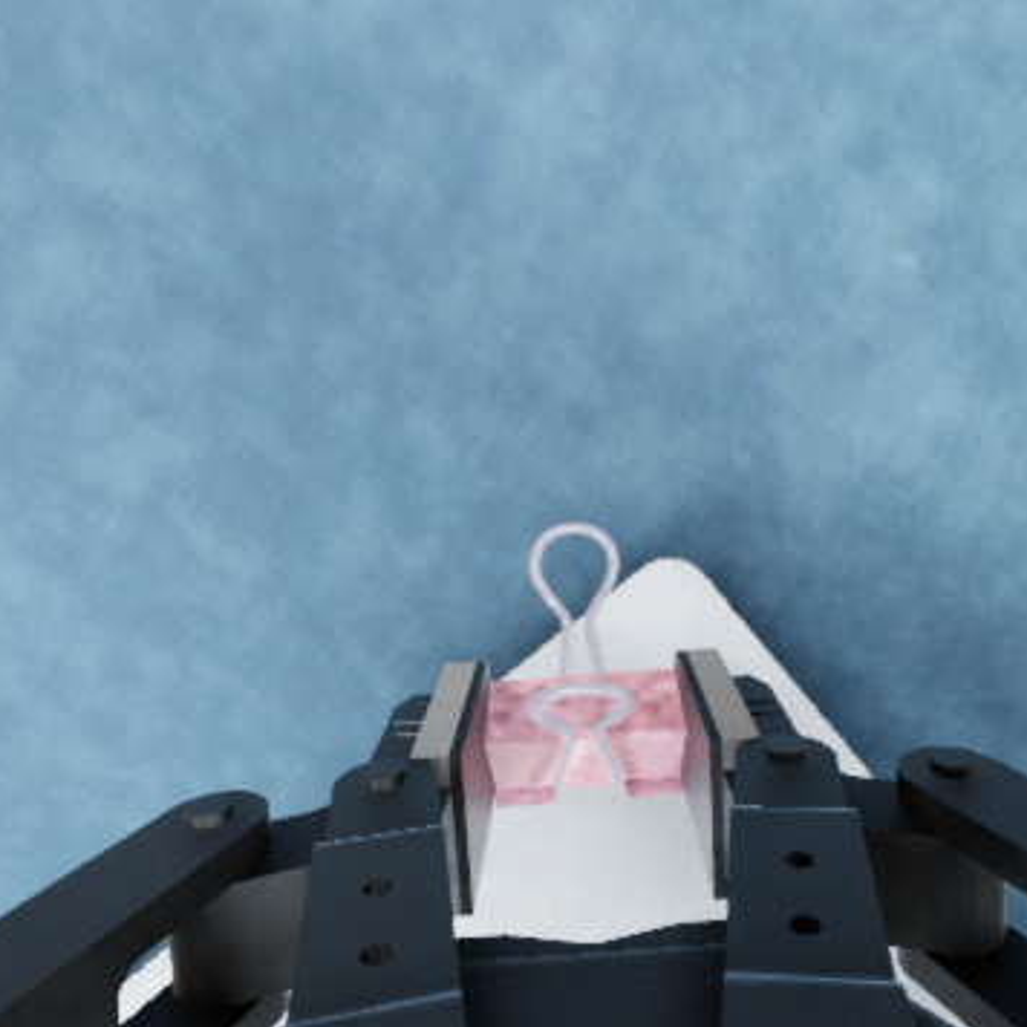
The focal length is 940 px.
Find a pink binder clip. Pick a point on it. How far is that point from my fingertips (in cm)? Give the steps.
Where the fingertips would meet: pixel (586, 728), depth: about 15.1 cm
Pink binder clip: pixel (587, 734), depth: about 14.4 cm
Ahead = object depth - fingertip depth = 14.4 - 15.1 = -0.7 cm
Right of the fingertips: about 0.0 cm
Down from the fingertips: about -0.1 cm
Straight-line distance = sqrt(ahead^2 + right^2 + down^2) = sqrt((-0.7)^2 + 0.0^2 + (-0.1)^2) = 0.7 cm
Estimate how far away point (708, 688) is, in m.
0.14
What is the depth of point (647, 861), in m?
0.23
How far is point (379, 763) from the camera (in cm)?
11.2
